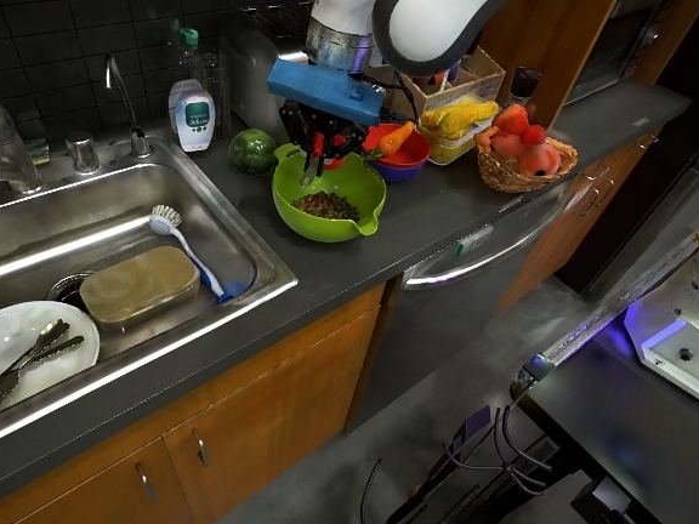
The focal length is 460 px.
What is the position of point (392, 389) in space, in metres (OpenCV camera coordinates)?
(0.120, 0.361, 1.305)

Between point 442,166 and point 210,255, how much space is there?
512 mm

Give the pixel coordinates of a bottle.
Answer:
[200,124]

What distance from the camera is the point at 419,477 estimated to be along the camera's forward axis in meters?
1.382

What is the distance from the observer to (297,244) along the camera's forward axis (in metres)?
0.769

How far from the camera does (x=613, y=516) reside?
544 millimetres

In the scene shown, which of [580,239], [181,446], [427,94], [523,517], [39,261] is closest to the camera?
[181,446]

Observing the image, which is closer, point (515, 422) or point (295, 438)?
point (295, 438)

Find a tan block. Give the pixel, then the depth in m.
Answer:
(163, 275), 0.799 m

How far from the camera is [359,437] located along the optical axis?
143.8 centimetres

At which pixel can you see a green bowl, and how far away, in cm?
(358, 187), 83.0 cm

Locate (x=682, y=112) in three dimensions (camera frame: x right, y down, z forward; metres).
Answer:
(0.998, -0.450, 1.421)

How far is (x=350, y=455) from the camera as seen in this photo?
1.395 m

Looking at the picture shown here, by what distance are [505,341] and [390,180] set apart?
109.4 cm

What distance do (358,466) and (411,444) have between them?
18.6 cm

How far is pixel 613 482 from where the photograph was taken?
57.5 cm

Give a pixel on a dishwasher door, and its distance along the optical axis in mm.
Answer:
(398, 352), 1108 mm

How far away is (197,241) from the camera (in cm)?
88.2

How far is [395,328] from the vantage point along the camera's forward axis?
97.6cm

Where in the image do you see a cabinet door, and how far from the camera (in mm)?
[226, 456], 895 mm

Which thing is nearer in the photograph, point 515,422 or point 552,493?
point 552,493

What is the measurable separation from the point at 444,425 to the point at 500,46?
1.120 m
